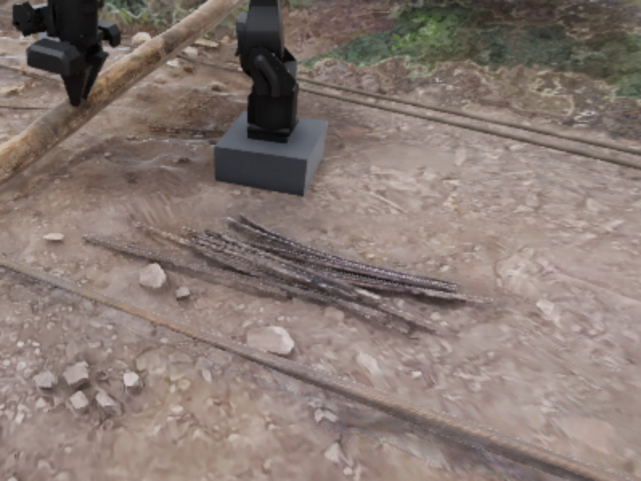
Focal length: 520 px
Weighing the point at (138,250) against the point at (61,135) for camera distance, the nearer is the point at (138,250).
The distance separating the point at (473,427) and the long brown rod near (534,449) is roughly 4.4 centimeters.
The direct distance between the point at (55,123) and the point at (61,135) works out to 2.1 centimeters.
